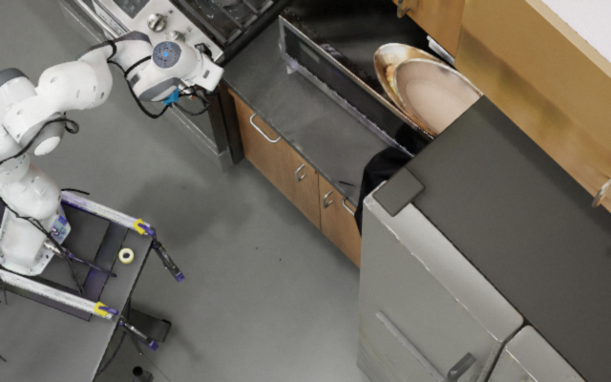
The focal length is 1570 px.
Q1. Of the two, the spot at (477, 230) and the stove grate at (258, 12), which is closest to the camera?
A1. the spot at (477, 230)

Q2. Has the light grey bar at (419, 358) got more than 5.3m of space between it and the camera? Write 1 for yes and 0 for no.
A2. 0

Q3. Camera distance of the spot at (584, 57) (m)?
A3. 2.58m

